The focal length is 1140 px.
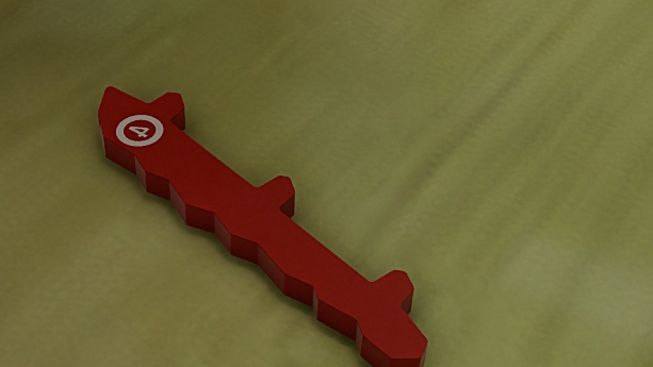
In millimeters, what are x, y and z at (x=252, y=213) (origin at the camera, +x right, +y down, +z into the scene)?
(-16, 7, 253)

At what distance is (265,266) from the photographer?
248 millimetres

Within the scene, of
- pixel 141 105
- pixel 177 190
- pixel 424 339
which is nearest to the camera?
pixel 424 339

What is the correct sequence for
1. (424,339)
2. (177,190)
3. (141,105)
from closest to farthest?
(424,339) < (177,190) < (141,105)

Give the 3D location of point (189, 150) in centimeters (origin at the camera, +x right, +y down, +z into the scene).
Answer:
(-3.2, -0.8, 26.7)

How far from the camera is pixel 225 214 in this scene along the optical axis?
0.828ft

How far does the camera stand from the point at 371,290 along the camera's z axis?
0.783 feet

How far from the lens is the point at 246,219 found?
0.25m

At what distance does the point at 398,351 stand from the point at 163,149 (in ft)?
0.25

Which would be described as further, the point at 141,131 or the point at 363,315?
the point at 141,131

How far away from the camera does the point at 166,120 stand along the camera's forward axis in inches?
10.78

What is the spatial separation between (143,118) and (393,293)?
0.08 m

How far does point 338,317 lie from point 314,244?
0.062 ft

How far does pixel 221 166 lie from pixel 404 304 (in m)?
0.06

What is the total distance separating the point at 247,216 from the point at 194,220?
0.044ft

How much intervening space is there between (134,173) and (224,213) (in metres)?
0.03

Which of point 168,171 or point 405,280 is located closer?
point 405,280

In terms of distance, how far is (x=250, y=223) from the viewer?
251mm

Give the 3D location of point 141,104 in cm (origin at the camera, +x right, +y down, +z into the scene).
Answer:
(-4.5, -1.9, 27.8)

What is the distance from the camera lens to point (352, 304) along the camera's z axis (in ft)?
0.77

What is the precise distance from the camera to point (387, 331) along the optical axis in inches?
9.10

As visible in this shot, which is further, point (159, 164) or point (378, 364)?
point (159, 164)

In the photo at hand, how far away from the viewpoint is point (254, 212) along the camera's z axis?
253 millimetres
